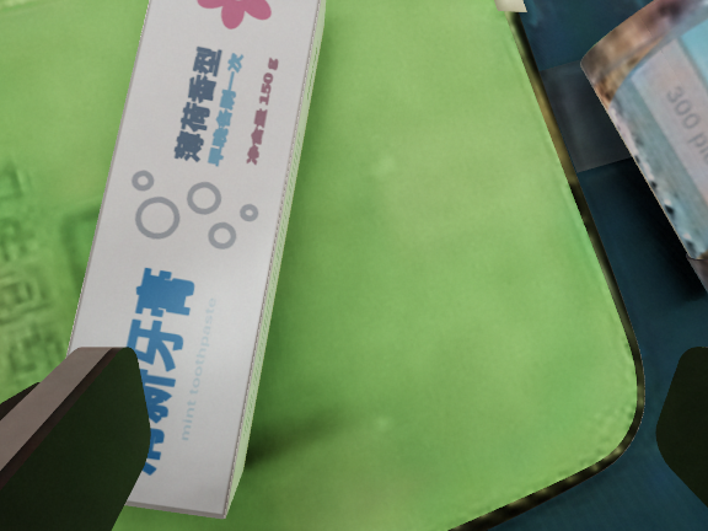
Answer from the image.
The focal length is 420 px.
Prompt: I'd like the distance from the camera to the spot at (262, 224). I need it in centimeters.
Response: approx. 13.4cm

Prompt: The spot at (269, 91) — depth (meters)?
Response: approx. 0.139m

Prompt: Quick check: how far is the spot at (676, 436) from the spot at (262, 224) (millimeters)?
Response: approx. 111mm

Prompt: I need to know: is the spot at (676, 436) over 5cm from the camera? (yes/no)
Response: yes

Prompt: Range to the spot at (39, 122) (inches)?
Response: approx. 6.6in

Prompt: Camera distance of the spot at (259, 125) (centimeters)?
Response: approx. 13.7cm

